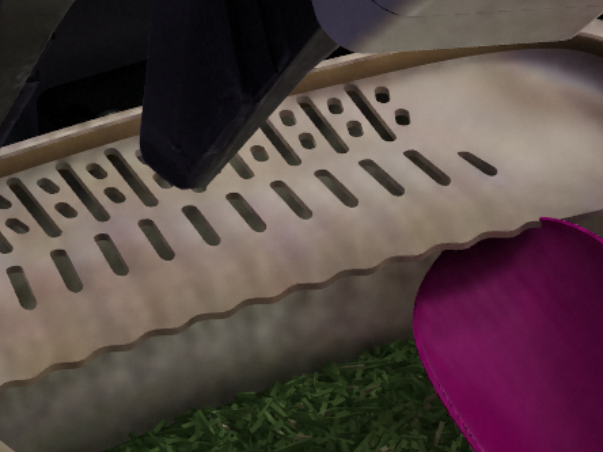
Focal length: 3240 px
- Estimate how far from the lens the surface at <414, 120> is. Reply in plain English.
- Roughly 31.6 inches from the viewpoint.
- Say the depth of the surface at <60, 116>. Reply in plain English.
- Looks like 36.4 inches.
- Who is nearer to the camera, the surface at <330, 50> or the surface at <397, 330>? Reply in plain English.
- The surface at <330, 50> is nearer.
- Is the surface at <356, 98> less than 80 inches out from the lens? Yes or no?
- Yes.
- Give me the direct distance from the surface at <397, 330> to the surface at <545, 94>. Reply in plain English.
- Estimated: 3.0 inches.
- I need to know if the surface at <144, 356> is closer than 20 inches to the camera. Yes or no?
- No.
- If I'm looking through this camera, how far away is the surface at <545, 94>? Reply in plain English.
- Maybe 31.9 inches.
